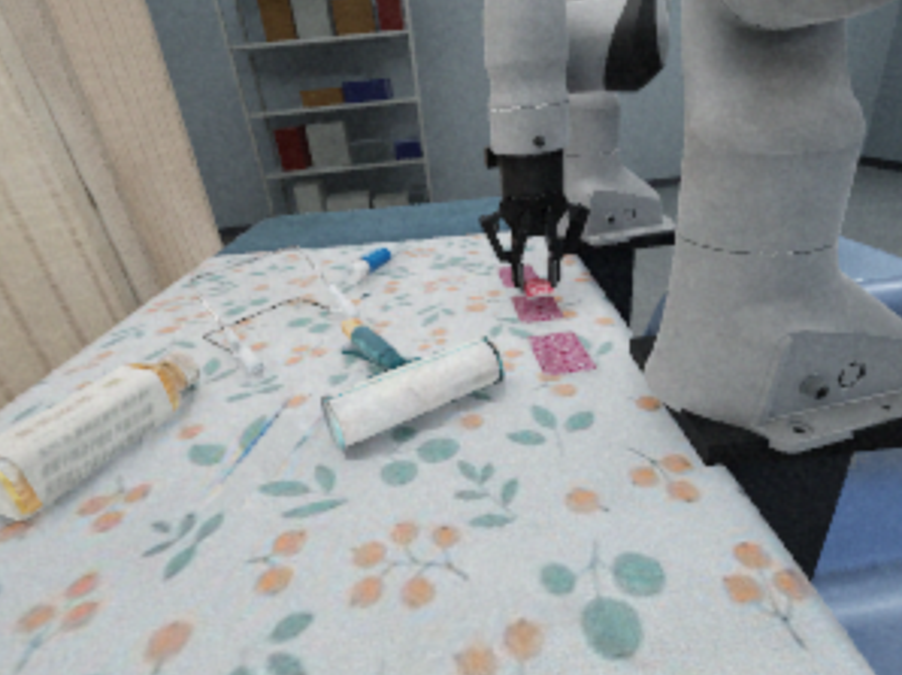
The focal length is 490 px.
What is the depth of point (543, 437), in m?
0.42
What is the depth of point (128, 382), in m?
0.45
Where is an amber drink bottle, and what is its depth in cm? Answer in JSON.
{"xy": [4, 485], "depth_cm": 36.1}
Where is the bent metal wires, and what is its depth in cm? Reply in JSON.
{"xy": [228, 334], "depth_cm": 55.7}
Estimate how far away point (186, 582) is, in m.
0.32
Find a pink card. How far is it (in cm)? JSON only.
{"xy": [555, 352], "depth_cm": 53.4}
